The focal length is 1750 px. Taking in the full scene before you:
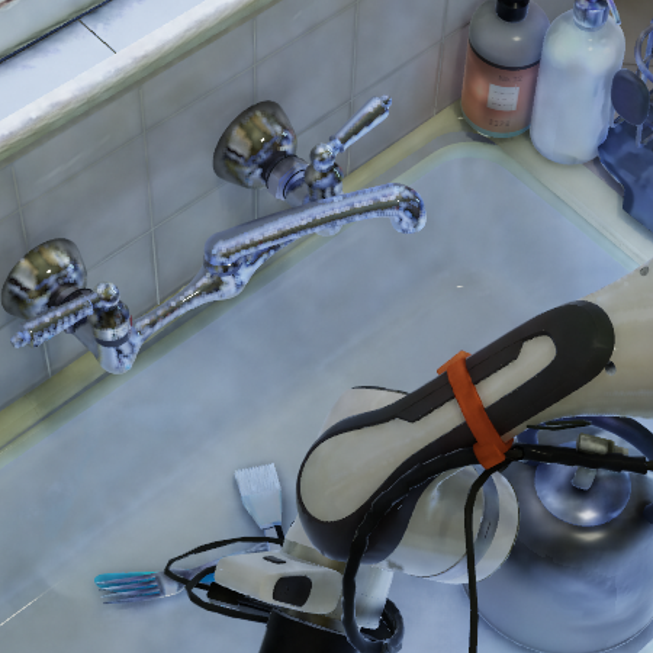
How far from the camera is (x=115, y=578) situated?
1.52 metres

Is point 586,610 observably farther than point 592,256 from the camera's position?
No

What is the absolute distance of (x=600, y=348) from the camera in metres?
1.12

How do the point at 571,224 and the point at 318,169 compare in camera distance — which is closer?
the point at 318,169

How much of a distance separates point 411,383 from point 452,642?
0.27m

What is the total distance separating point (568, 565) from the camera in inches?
55.37

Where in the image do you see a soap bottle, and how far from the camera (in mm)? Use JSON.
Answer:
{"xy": [491, 58], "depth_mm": 1521}

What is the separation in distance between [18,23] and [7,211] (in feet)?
0.42

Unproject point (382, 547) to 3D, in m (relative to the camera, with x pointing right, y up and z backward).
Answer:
(0.037, -0.149, -1.175)

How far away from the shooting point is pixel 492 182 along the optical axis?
163.8cm

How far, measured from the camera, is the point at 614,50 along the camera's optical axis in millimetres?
1488

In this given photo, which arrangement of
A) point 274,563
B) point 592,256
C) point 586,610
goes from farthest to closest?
point 592,256
point 586,610
point 274,563

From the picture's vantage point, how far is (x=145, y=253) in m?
1.42

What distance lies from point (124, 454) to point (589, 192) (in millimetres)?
473

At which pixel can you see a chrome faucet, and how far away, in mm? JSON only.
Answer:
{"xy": [266, 131], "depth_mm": 1386}

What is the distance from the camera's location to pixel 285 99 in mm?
1420

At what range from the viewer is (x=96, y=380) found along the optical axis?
145.2 centimetres

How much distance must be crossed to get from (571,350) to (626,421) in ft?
0.81

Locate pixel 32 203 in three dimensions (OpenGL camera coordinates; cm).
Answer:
(-20.7, 8.6, -127.3)
